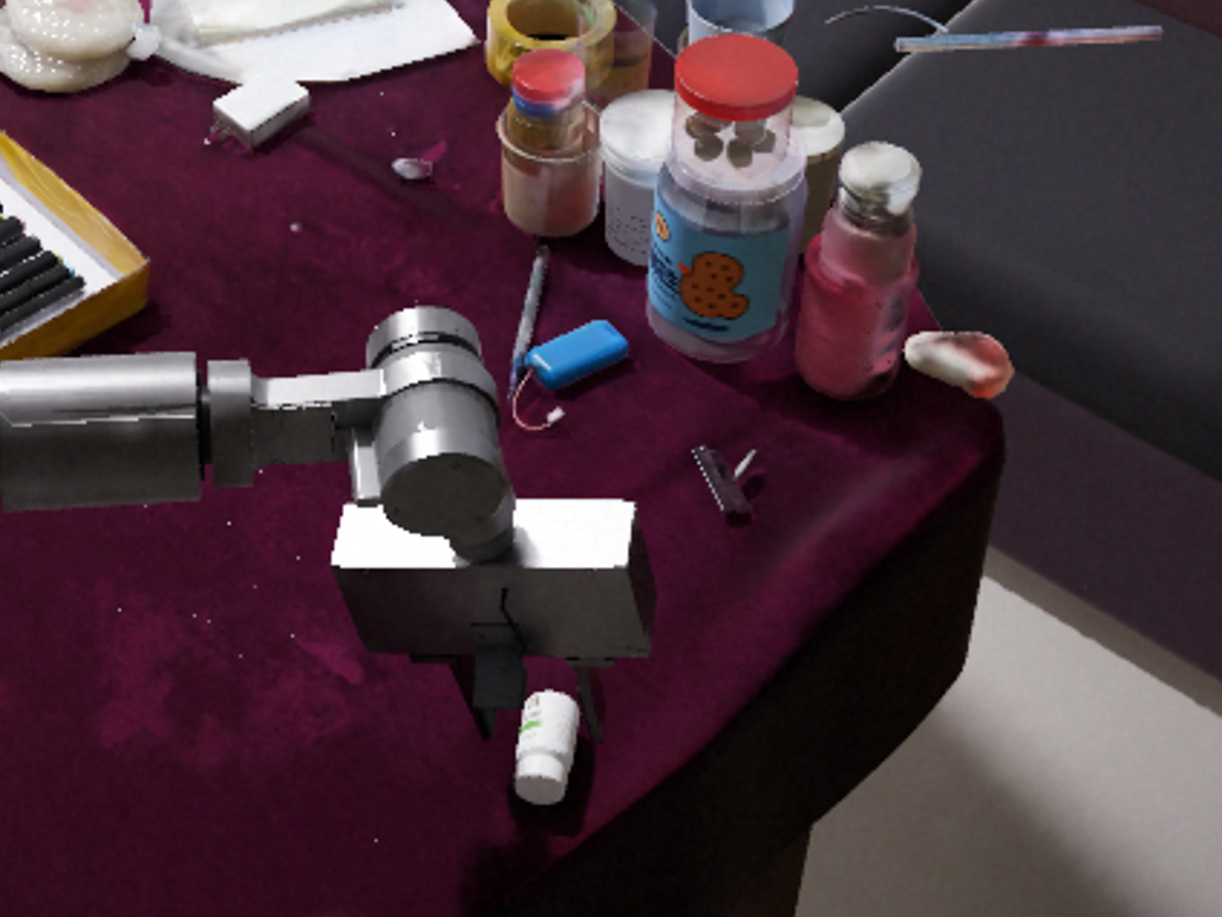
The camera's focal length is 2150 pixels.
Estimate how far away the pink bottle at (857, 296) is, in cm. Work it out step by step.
True size ~ 7.4 cm
Edge pixels: (804, 287), (910, 305)
Apparent size = sqrt((910 - 804)**2 + (305 - 287)**2) = 108 px
Distance = focal length * true size / apparent size = 2150 * 7.4 / 108 = 147.3 cm
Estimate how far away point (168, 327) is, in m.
1.605
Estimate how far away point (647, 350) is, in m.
1.592
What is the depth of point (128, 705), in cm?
134.4
